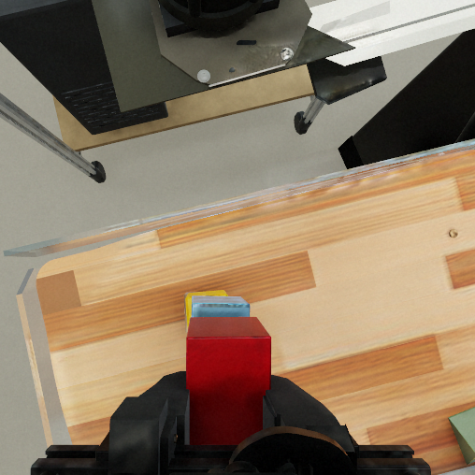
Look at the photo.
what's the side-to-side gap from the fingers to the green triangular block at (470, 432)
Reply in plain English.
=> Approximately 0.192 m right.
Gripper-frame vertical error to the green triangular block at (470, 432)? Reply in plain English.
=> A correction of 0.074 m down.
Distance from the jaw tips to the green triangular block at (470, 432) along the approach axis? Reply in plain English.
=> The green triangular block at (470, 432): 0.121 m.
